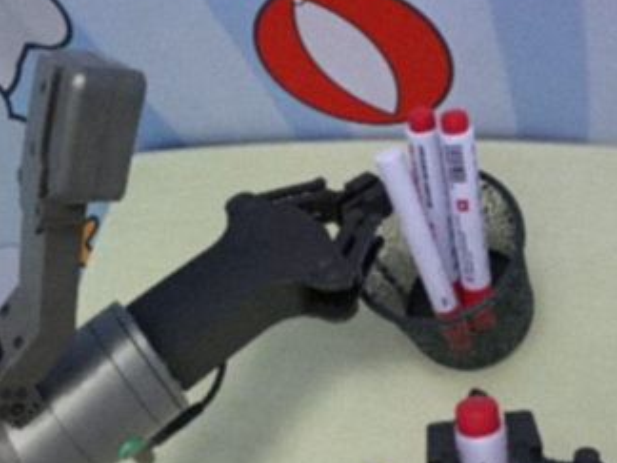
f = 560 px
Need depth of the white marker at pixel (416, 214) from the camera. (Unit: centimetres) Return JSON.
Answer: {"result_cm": 27.8}
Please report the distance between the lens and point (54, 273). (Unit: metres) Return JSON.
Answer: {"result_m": 0.175}
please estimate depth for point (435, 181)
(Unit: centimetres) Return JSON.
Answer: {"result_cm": 27.6}
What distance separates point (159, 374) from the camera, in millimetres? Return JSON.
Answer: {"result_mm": 217}
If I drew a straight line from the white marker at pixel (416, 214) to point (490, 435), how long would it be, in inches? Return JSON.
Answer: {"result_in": 5.8}
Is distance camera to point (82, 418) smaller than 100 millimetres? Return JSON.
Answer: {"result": false}
